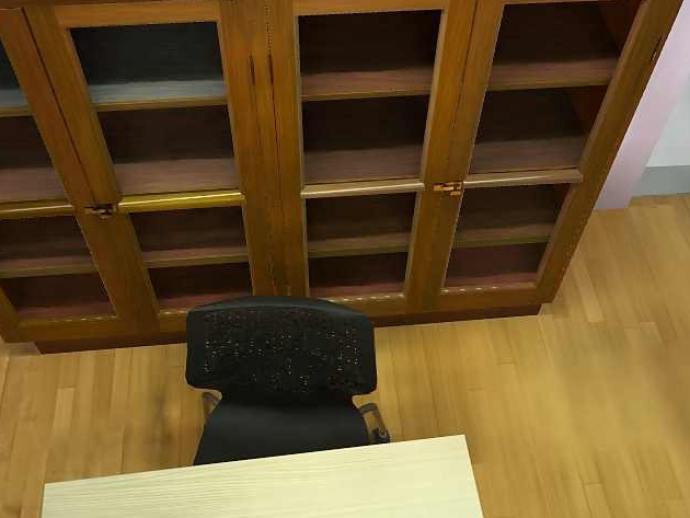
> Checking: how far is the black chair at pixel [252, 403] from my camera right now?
About 7 feet from the camera.
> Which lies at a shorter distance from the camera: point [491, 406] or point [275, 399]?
The closer one is point [275, 399].
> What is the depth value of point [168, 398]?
It's 8 feet away.
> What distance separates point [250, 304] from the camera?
Point [250, 304] sits about 6 feet away.
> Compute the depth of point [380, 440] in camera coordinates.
Roughly 8 feet from the viewpoint.
